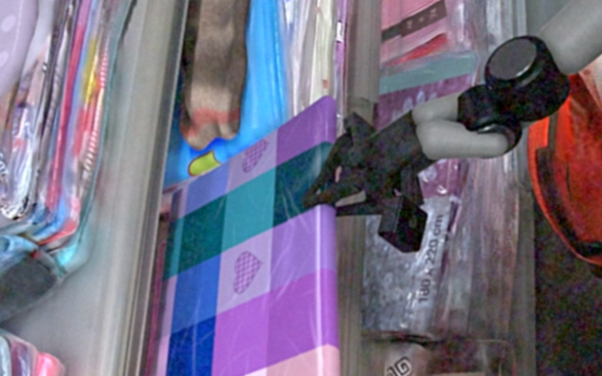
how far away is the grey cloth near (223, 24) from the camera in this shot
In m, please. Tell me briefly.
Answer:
It's roughly 1.50 meters from the lens.
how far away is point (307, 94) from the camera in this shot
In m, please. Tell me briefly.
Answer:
It's roughly 1.53 meters from the lens.
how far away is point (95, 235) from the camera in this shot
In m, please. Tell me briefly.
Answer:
It's roughly 1.18 meters from the lens.
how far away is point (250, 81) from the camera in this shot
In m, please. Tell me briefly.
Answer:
It's roughly 1.48 meters from the lens.
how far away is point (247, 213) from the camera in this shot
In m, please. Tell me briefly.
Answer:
It's roughly 1.32 meters from the lens.
